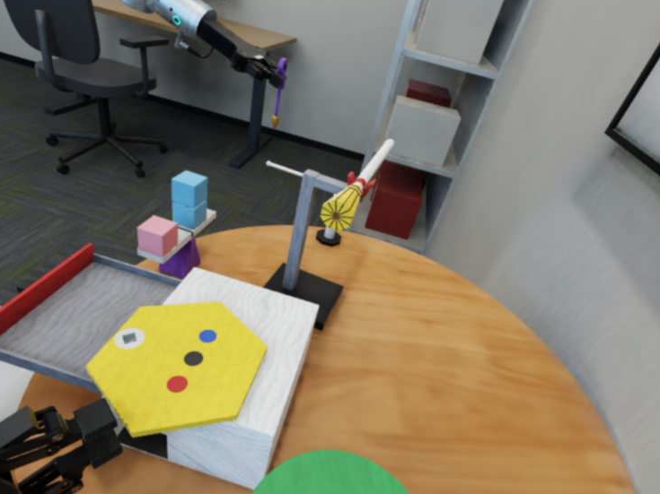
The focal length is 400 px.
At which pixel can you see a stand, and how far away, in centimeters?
(296, 285), 51.0 centimeters

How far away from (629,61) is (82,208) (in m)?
2.05

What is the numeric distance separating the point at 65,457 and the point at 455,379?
1.231 feet

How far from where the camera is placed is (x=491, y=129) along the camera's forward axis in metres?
1.40

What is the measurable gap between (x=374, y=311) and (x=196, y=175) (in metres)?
0.28

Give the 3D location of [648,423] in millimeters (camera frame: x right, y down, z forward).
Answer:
(328, 182, 410)

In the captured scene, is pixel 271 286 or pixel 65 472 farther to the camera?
pixel 271 286

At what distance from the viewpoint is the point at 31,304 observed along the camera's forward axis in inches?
13.31

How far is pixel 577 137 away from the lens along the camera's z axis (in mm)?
751

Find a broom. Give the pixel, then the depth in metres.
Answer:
(348,200), 0.345 metres

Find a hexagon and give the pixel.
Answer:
(189,368)

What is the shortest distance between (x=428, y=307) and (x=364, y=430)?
0.726ft

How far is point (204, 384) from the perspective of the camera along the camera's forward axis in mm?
282

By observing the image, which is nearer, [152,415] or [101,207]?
[152,415]

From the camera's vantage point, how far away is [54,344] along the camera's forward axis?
0.32 metres

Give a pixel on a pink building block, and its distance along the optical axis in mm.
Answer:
(160,235), 413 mm

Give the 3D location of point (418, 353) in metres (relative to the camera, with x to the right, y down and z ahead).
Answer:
(0.105, 0.128, 0.475)

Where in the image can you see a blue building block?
(187, 188)

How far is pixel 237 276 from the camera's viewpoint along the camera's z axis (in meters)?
0.52

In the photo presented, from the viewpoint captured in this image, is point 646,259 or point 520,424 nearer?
point 520,424

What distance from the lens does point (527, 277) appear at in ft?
2.56

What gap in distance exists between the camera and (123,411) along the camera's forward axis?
0.25 m
